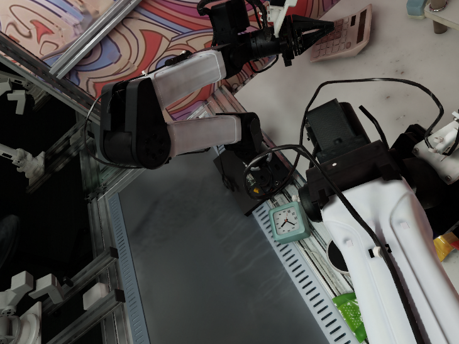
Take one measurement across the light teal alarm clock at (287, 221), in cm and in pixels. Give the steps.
True size ~ 6.9 cm
Edges: (283, 205), (293, 241)
Size in the image = sqrt((293 - 283)**2 + (241 - 205)**2) = 37 px
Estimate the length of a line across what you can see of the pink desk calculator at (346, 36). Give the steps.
True size ~ 14.6 cm
Edges: (311, 53), (370, 26)
Size in the image = sqrt((370 - 311)**2 + (53 - 26)**2) = 65 px
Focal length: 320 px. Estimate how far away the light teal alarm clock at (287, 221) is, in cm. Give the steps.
Depth = focal length * true size / size in the image = 320 * 6.9 / 37 = 59.7 cm
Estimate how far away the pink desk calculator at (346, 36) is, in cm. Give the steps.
Depth = focal length * true size / size in the image = 320 * 14.6 / 65 = 71.9 cm
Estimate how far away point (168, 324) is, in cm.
67.8
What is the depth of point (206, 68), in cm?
55.0
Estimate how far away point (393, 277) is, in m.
0.163
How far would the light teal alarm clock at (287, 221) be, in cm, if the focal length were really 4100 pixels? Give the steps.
Depth = focal length * true size / size in the image = 4100 * 6.9 / 37 = 764.6 cm
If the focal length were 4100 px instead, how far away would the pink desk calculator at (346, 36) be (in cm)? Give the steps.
Depth = focal length * true size / size in the image = 4100 * 14.6 / 65 = 920.9 cm
